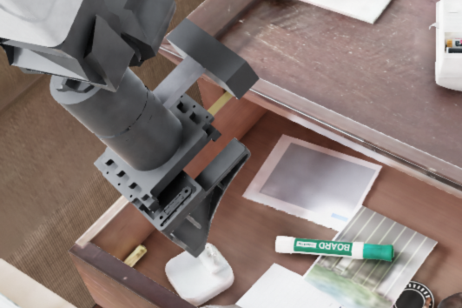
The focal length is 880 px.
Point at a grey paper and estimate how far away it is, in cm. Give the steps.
Position in the image: (304, 169)
Endpoints: (262, 164), (364, 200)
Apparent span = √((364 - 262)² + (200 - 164)²) = 108 px
Real span ≈ 12.8 cm
Distance from the camera = focal length × real span / apparent span = 880 × 12.8 / 108 = 104.3 cm
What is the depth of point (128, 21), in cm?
65.7
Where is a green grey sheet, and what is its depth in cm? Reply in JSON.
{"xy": [359, 285], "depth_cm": 89.5}
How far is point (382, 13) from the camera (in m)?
1.000
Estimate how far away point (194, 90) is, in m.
1.499
